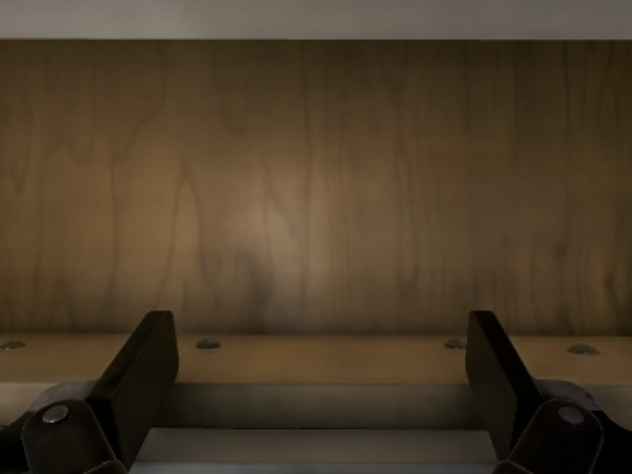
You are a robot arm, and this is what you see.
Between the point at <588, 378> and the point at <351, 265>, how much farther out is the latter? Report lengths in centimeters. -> 8
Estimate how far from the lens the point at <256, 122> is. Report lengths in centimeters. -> 23
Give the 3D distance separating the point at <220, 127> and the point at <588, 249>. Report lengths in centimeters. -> 19
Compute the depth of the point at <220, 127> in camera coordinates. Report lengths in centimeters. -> 23
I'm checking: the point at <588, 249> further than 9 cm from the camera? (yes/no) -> yes
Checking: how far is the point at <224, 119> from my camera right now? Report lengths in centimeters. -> 23
